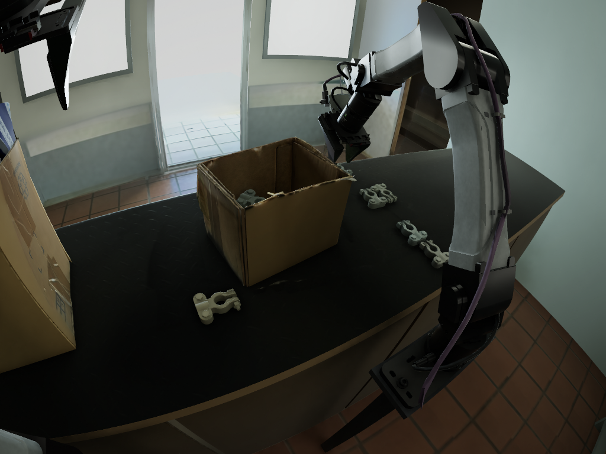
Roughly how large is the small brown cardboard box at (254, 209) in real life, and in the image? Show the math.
Actual size ≈ 24.8 cm
Opposite edges: (206, 233), (341, 168)
Size in the image = √((341 - 206)² + (233 - 168)²) = 150 px
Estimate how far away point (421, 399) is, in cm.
24.1
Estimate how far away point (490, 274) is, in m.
0.254
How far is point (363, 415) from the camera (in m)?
0.564
